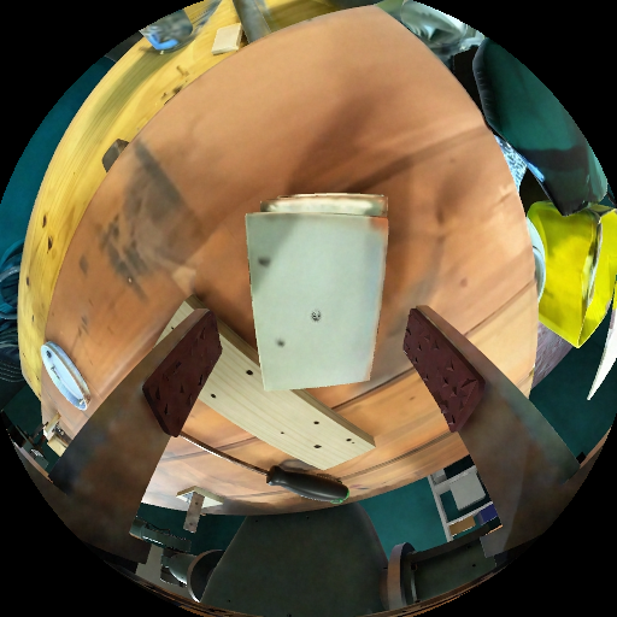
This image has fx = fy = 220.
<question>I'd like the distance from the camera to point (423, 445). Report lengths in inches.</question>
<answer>7.0 inches, roughly.</answer>
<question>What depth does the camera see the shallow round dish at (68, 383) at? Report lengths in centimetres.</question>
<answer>I'd estimate 16.1 centimetres.</answer>
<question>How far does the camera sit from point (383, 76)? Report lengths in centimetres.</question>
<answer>It's about 6.7 centimetres away.</answer>
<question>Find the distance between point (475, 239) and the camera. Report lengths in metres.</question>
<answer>Somewhere near 0.102 metres.</answer>
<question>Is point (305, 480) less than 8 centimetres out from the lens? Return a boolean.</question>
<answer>False</answer>
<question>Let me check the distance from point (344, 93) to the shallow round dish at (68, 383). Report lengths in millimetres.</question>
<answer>406 millimetres or so.</answer>
